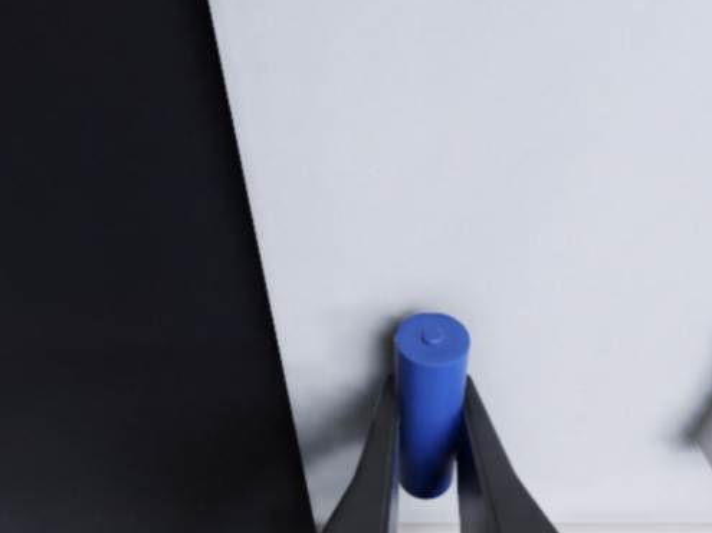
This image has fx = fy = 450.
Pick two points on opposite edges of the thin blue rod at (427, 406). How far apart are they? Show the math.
Physical size ≈ 1.3 cm
Opposite edges: (398, 406), (461, 406)
Size in the image = 461 - 398 = 63 px
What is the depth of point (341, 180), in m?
0.08
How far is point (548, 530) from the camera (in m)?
0.07
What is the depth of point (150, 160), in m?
0.09
